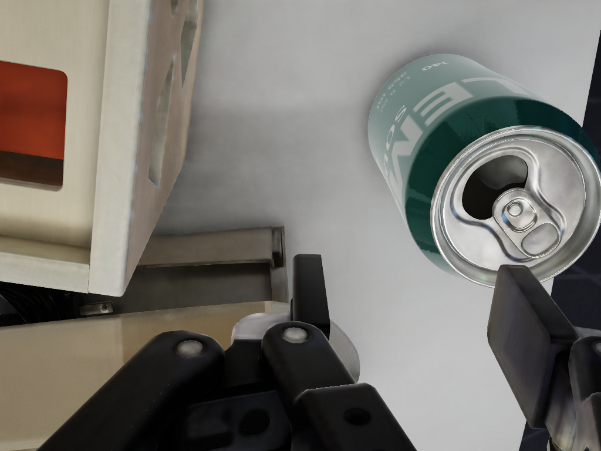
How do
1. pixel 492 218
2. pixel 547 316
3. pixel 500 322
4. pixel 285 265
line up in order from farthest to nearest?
pixel 285 265 > pixel 492 218 > pixel 500 322 > pixel 547 316

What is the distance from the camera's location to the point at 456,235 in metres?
0.218

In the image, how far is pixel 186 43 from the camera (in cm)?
27.9

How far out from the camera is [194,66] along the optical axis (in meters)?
0.301

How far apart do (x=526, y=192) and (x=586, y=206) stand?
0.021 meters

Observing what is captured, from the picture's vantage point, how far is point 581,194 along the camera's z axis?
214 millimetres

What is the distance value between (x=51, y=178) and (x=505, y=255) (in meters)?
0.162

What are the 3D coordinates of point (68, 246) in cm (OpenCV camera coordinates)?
(-6.8, 0.6, 20.0)

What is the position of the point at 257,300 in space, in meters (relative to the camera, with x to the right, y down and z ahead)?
(-0.021, 0.037, 0.332)

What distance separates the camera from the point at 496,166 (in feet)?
0.725

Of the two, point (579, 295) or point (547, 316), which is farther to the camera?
point (579, 295)

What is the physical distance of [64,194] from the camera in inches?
7.72

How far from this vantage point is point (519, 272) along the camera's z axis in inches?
6.29

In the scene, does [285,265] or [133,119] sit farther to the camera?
[285,265]

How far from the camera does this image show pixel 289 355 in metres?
0.115

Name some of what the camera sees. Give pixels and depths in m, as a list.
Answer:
- green soda can [527, 157]: 0.209 m

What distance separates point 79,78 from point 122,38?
0.072ft

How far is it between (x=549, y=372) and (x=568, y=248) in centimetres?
9.6
